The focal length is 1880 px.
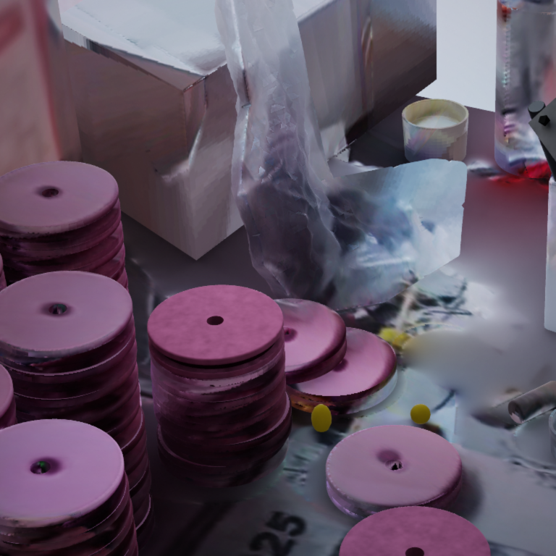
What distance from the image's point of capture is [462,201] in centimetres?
145.9

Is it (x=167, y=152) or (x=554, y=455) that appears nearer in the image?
(x=554, y=455)

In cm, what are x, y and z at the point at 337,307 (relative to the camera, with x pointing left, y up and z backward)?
(-4.4, -2.2, -138.6)

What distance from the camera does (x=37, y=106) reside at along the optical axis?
4.855ft

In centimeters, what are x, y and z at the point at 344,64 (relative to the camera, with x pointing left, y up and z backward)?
(-5.5, 17.9, -157.1)

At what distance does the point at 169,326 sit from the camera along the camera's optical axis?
1204 mm

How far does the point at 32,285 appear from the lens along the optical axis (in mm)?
1133

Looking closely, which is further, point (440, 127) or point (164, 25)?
point (440, 127)

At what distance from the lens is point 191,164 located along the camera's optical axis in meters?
1.423

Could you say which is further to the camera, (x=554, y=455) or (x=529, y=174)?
(x=529, y=174)

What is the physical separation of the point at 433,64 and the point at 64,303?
680mm

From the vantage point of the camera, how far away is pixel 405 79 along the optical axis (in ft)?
5.470

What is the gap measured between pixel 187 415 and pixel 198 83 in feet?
1.018

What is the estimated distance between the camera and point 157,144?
4.749ft

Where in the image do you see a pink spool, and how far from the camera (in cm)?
(203,334), 119.4 cm

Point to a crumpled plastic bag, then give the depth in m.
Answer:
(378, 246), 1.422 m

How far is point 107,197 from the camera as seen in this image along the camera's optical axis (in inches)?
47.43

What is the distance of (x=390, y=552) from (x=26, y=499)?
23.5cm

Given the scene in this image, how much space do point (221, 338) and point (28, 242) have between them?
136mm
